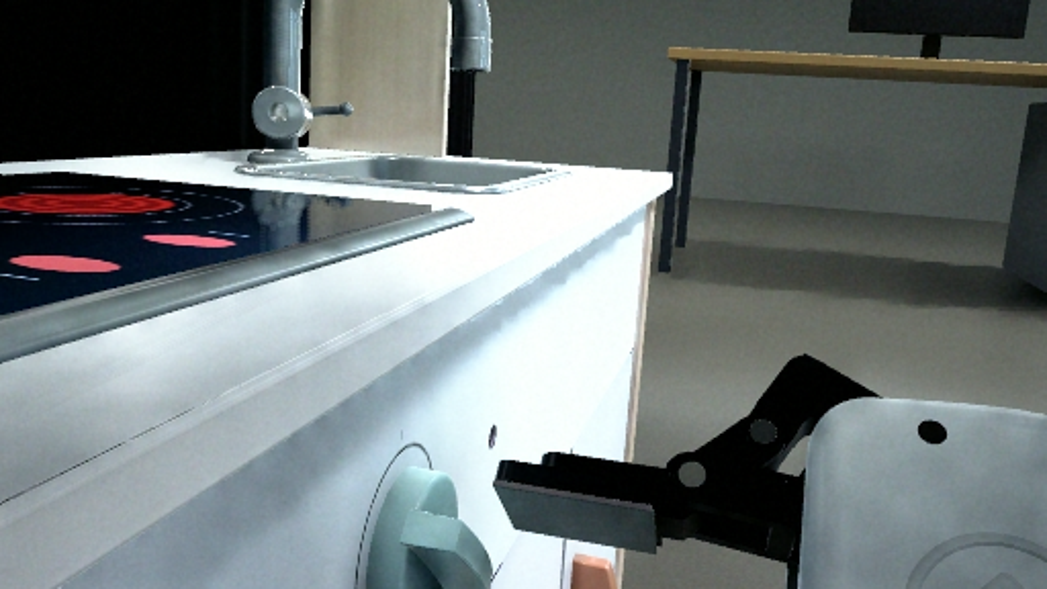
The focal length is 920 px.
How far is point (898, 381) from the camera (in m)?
1.983
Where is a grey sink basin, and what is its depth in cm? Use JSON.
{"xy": [430, 168], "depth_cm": 60.7}
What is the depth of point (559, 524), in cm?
23.2
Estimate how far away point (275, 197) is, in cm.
31.9
